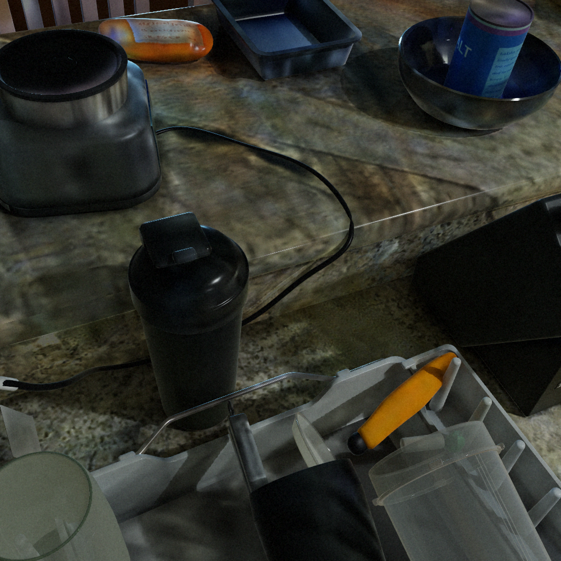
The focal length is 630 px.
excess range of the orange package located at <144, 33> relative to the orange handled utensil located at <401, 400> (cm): 27.4
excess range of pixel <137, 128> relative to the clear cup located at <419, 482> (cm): 13.6
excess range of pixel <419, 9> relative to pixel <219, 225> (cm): 33.4
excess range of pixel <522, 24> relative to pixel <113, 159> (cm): 10.6
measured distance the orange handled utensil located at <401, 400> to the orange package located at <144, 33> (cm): 55.4
